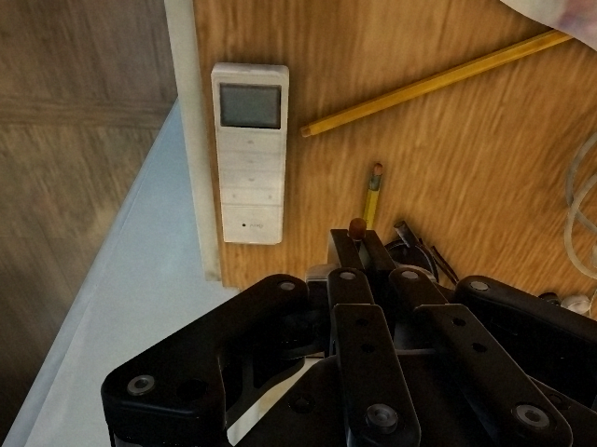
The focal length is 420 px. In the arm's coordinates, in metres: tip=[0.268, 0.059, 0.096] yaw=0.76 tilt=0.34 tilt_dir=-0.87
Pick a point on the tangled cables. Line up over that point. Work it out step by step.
Tangled cables: at (570, 218)
Going straight down, the gripper lands at: (330, 118)
Error right in the picture: about 0.155 m
Error up in the picture: about -0.044 m
Picture right, in the arm's axes = (cos(yaw), sin(yaw)) = (cos(0.76), sin(0.76)) = (0.725, 0.689)
Picture up, in the arm's axes = (-sin(yaw), cos(yaw)) = (-0.689, 0.725)
Move = error right * picture right + error up * picture up = 0.155 * (0.725, 0.689) + (-0.044) * (-0.689, 0.725) = (0.143, 0.075) m
New position = tip + move = (0.268, 0.059) + (0.143, 0.075) = (0.411, 0.134) m
Distance to move = sqrt(0.143^2 + 0.075^2) = 0.161 m
Lined up before moving (within 0.02 m)? 0.161 >= 0.02, so no
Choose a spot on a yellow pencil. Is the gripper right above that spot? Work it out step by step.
Yellow pencil: at (387, 99)
Going straight down, the gripper lands at: (330, 118)
Error right in the picture: about 0.032 m
Error up in the picture: about 0.015 m
Picture right, in the arm's axes = (cos(yaw), sin(yaw)) = (cos(0.76), sin(0.76)) = (0.725, 0.689)
Picture up, in the arm's axes = (-sin(yaw), cos(yaw)) = (-0.689, 0.725)
Move = error right * picture right + error up * picture up = 0.032 * (0.725, 0.689) + 0.015 * (-0.689, 0.725) = (0.013, 0.033) m
New position = tip + move = (0.268, 0.059) + (0.013, 0.033) = (0.281, 0.092) m
Distance to move = sqrt(0.013^2 + 0.033^2) = 0.035 m
Lined up (within 0.02 m)? 0.035 >= 0.02, so no
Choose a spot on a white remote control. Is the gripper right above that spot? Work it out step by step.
White remote control: at (257, 116)
Going straight down, the gripper lands at: (330, 118)
Error right in the picture: about -0.044 m
Error up in the picture: about 0.003 m
Picture right, in the arm's axes = (cos(yaw), sin(yaw)) = (cos(0.76), sin(0.76)) = (0.725, 0.689)
Picture up, in the arm's axes = (-sin(yaw), cos(yaw)) = (-0.689, 0.725)
Move = error right * picture right + error up * picture up = -0.044 * (0.725, 0.689) + 0.003 * (-0.689, 0.725) = (-0.034, -0.028) m
New position = tip + move = (0.268, 0.059) + (-0.034, -0.028) = (0.234, 0.031) m
Distance to move = sqrt((-0.034)^2 + (-0.028)^2) = 0.044 m
Lined up (within 0.02 m)? 0.044 >= 0.02, so no
